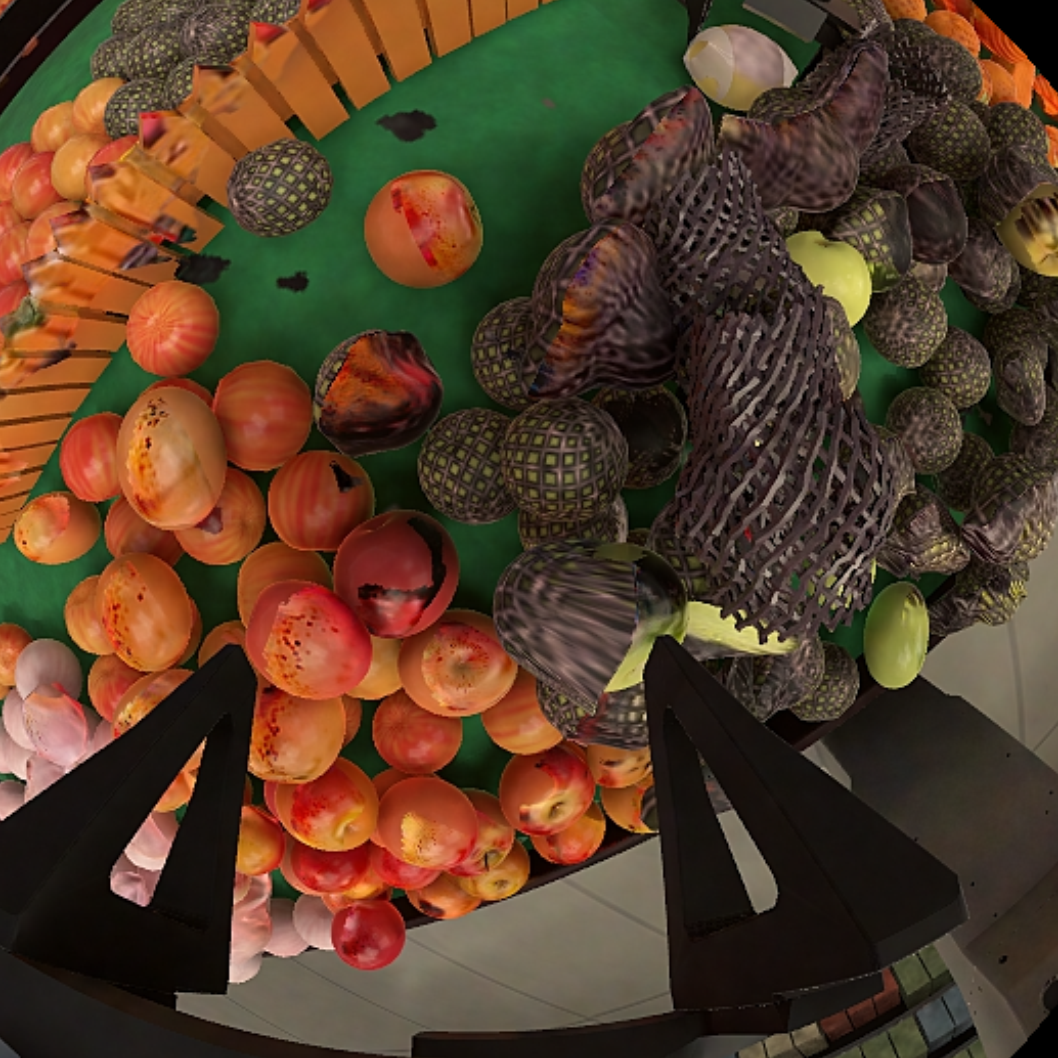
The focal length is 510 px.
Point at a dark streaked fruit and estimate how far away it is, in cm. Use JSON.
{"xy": [588, 629], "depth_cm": 17.8}
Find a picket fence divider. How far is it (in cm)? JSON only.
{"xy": [314, 58], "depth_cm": 21.2}
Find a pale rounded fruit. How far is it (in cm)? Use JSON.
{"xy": [729, 68], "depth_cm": 21.1}
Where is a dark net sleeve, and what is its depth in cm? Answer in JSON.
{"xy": [772, 246], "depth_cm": 15.8}
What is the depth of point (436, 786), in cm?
34.3
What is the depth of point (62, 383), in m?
0.315
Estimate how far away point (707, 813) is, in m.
0.084
